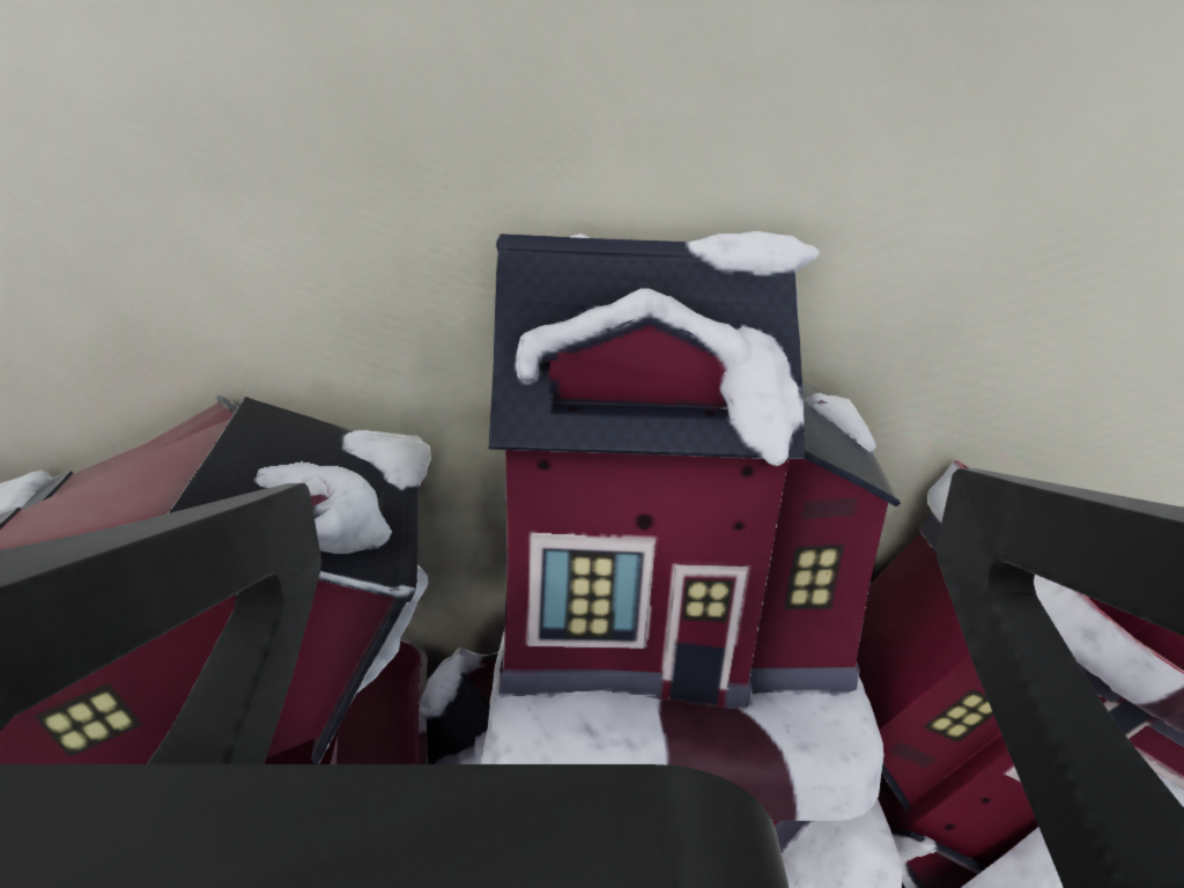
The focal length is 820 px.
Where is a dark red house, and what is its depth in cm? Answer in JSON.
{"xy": [626, 641], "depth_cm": 17.8}
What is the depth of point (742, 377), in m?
0.16
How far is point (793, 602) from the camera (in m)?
0.18
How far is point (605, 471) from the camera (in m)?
0.16
